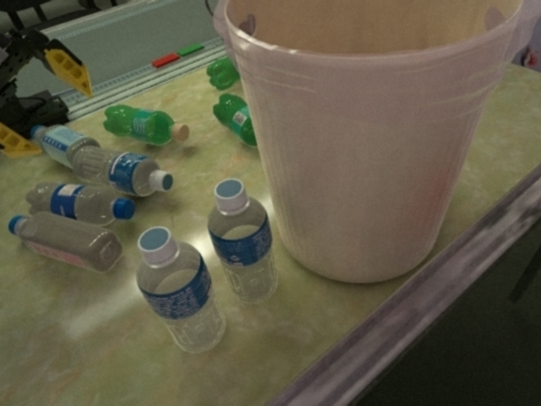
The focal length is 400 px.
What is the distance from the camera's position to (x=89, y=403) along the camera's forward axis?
0.43 metres

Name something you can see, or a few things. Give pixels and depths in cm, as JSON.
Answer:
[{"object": "bin", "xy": [344, 172], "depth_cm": 35.0}, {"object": "clear plastic bottle", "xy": [180, 296], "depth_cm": 36.5}]

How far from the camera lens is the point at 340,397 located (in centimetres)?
41.1

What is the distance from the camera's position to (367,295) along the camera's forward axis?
47.5 cm

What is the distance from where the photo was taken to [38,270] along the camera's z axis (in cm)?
56.9

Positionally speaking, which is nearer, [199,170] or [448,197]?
[448,197]

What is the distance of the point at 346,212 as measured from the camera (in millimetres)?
390

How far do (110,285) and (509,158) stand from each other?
2.020ft

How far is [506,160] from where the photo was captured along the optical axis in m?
0.61

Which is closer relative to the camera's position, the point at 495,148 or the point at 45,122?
the point at 495,148

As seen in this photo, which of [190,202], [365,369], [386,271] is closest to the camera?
[365,369]

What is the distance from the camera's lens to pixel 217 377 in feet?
1.41

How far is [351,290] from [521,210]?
11.16 inches

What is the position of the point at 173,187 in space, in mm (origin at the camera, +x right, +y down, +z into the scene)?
(-157, -25, 658)

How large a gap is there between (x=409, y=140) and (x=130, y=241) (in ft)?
1.40

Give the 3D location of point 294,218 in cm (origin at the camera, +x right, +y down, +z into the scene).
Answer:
(2.7, 1.7, 44.7)

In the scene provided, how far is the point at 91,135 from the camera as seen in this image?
0.80 metres

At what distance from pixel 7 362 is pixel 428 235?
50.6 centimetres
